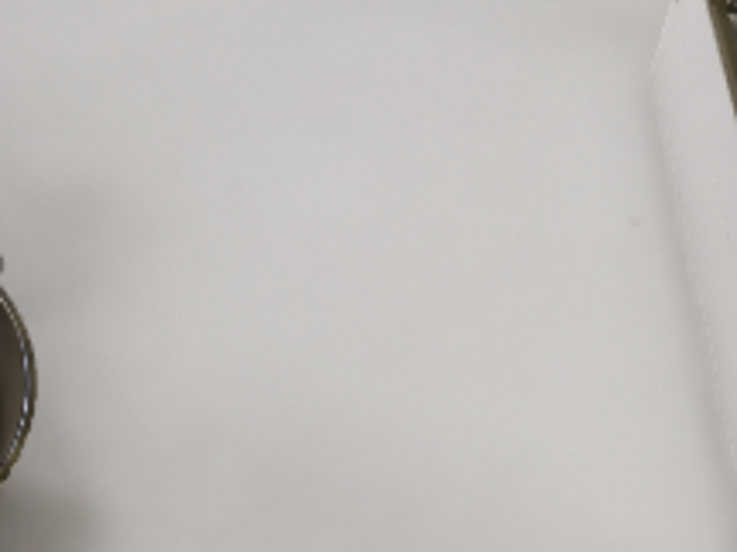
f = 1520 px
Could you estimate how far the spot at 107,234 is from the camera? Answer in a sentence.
In camera coordinates, the spot at 107,234 has a depth of 393 mm.

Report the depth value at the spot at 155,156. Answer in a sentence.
Along the camera's viewing axis, the spot at 155,156 is 418 mm out.

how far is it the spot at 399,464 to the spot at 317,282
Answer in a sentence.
The distance of the spot at 399,464 from the spot at 317,282 is about 61 mm.

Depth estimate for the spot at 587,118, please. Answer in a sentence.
As far as I can tell, the spot at 587,118 is 450 mm from the camera.

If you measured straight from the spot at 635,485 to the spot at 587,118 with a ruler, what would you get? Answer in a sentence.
The spot at 635,485 and the spot at 587,118 sit about 137 mm from each other.

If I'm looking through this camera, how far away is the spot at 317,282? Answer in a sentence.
The distance between the lens and the spot at 317,282 is 388 mm.

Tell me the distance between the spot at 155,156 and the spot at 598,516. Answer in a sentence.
A string stretched from the spot at 155,156 to the spot at 598,516 would measure 159 mm.

